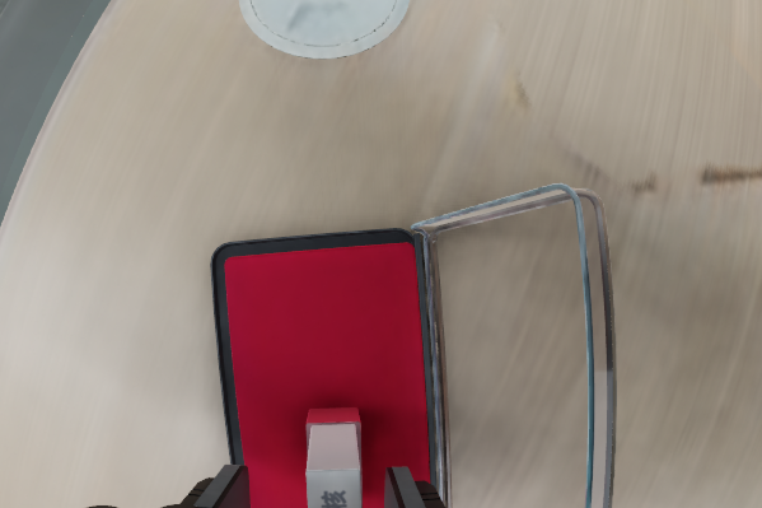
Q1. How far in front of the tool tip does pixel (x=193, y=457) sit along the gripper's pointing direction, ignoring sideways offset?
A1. 4.5 centimetres forward.

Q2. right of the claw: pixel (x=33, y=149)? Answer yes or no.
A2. no

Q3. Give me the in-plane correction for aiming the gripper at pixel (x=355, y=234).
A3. 1.3 centimetres right and 8.7 centimetres up should do it.

